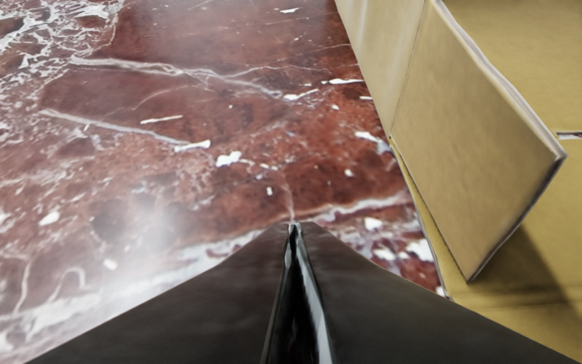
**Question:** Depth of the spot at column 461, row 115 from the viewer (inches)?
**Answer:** 2.7 inches.

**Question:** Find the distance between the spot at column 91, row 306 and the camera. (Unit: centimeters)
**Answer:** 8.1 centimeters.

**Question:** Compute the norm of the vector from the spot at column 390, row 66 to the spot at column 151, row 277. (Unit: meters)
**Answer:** 0.096 meters.

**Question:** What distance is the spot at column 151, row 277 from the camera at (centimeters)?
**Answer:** 8.5 centimeters.

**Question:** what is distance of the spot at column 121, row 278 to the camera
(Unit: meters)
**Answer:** 0.085 meters.

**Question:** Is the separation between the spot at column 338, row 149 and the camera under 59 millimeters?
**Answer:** Nope.

